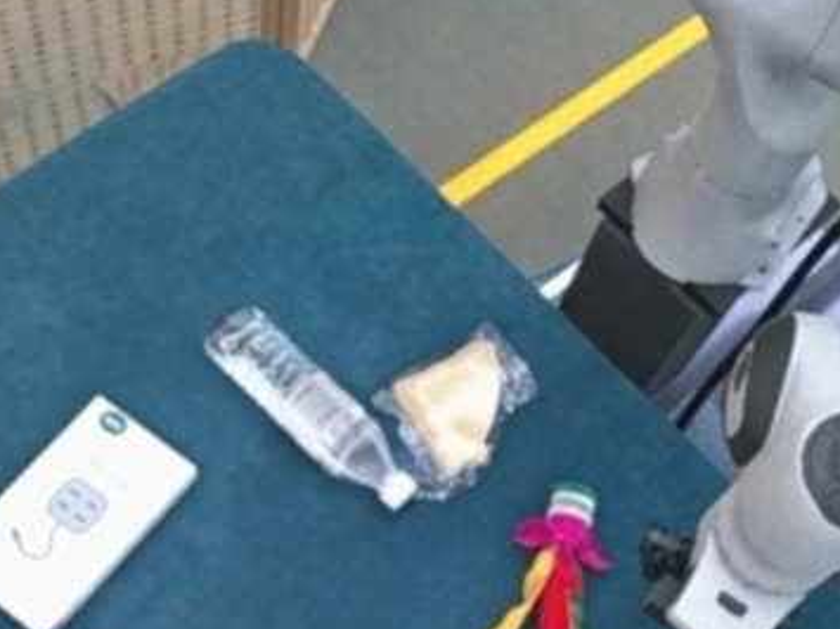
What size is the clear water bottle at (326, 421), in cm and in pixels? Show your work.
Real span ≈ 21.4 cm
Edge pixels: (220, 315), (389, 484)
Apparent span = √((389 - 220)² + (484 - 315)²) = 239 px
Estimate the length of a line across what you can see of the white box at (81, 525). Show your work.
Real span ≈ 11.5 cm
Edge pixels: (23, 472), (120, 560)
Apparent span = √((120 - 23)² + (560 - 472)²) = 131 px
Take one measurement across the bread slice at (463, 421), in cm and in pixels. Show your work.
Real span ≈ 11.2 cm
Edge pixels: (426, 361), (489, 462)
Apparent span = √((489 - 426)² + (462 - 361)²) = 119 px
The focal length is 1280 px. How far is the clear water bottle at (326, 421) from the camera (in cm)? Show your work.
Depth = focal length · real span / apparent span = 1280 · 21.4 / 239 = 114.6 cm
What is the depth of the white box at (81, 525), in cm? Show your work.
Depth = focal length · real span / apparent span = 1280 · 11.5 / 131 = 112.4 cm
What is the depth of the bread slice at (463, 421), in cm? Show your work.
Depth = focal length · real span / apparent span = 1280 · 11.2 / 119 = 120.5 cm
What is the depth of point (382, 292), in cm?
125.1
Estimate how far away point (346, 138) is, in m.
1.313
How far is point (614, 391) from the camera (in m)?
1.246
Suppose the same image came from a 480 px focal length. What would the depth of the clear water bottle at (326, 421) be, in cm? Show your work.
Depth = focal length · real span / apparent span = 480 · 21.4 / 239 = 43.0 cm
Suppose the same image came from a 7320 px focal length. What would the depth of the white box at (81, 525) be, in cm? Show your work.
Depth = focal length · real span / apparent span = 7320 · 11.5 / 131 = 642.6 cm
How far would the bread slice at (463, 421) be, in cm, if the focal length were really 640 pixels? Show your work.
Depth = focal length · real span / apparent span = 640 · 11.2 / 119 = 60.2 cm
